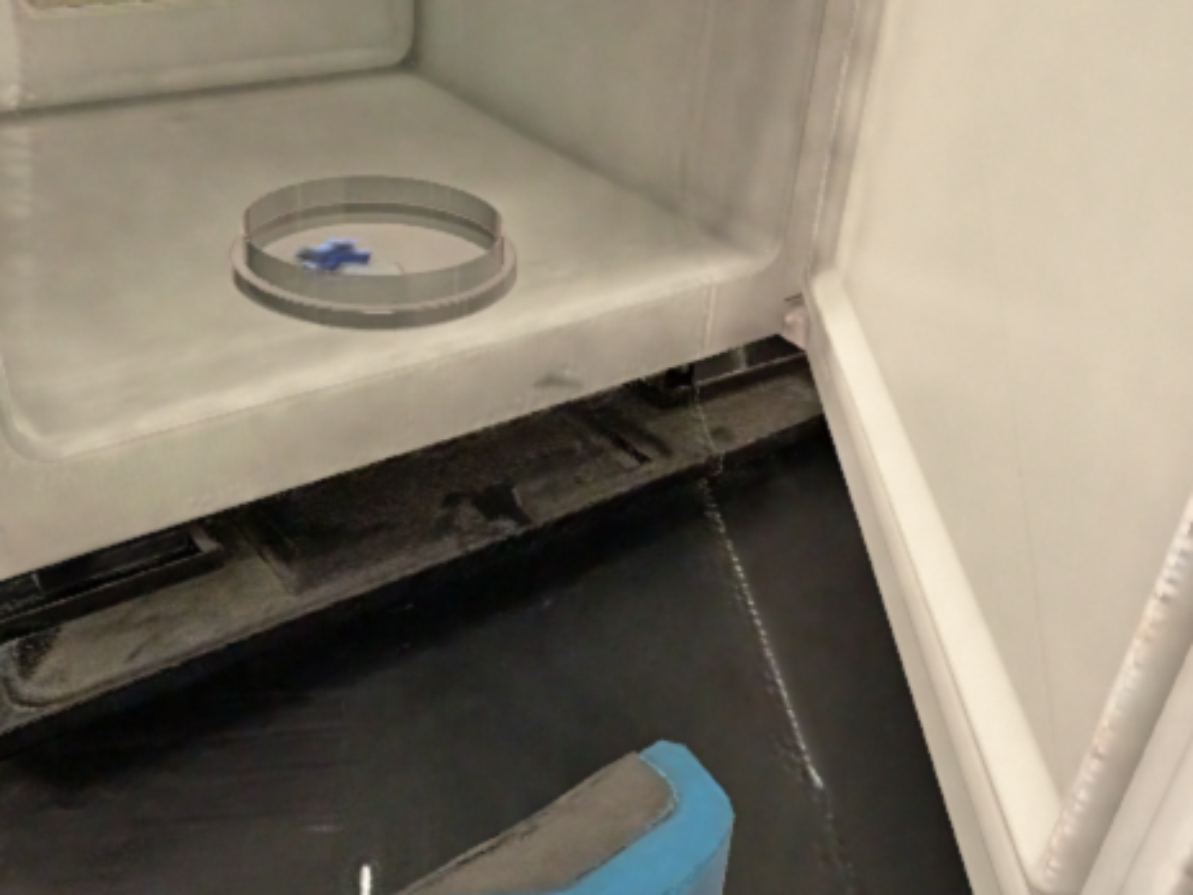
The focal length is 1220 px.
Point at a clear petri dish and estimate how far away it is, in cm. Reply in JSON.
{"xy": [420, 227], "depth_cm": 45.0}
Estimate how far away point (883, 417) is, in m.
0.34
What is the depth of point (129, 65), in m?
0.53
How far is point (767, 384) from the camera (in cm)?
48.9
